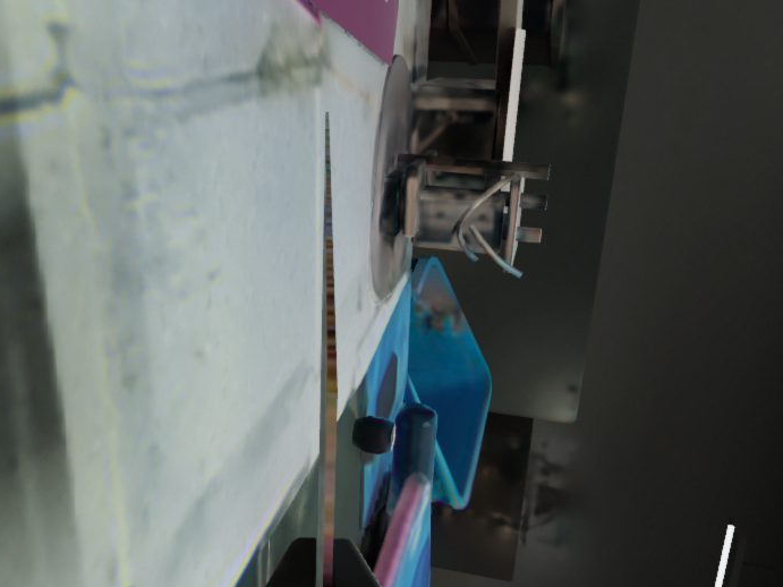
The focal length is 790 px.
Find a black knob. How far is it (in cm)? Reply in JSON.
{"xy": [372, 439], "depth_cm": 98.4}
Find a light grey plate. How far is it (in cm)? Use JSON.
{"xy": [328, 461], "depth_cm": 8.6}
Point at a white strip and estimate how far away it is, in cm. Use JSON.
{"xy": [509, 126], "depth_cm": 103.4}
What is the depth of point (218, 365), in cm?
47.8
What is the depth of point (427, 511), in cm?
130.4
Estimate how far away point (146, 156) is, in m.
0.366
